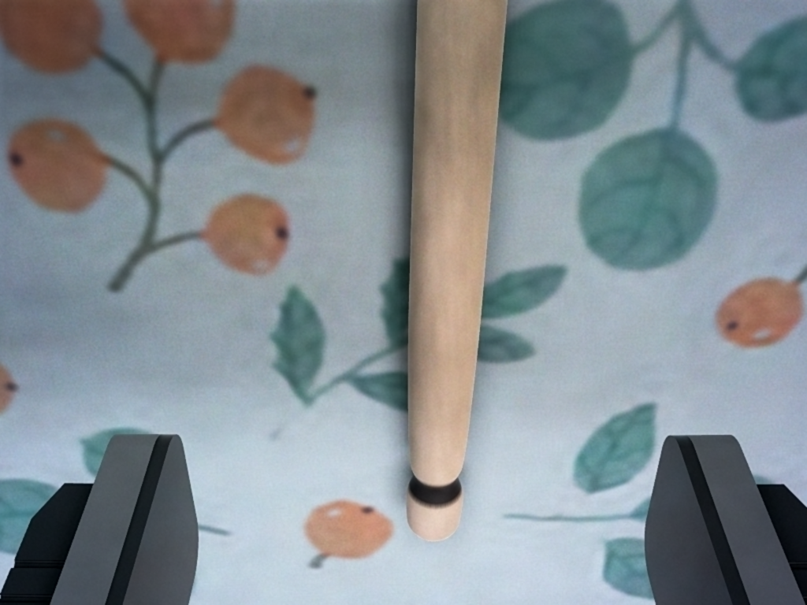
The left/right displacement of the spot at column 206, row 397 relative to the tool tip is 0.052 m to the left.
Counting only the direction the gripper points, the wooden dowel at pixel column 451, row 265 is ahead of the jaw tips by 0.093 m.
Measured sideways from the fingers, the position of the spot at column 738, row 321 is 0.079 m to the right.
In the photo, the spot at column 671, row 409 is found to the right of the gripper.
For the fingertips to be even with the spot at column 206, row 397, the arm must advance 0.108 m.
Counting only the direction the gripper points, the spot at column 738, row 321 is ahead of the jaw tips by 0.111 m.
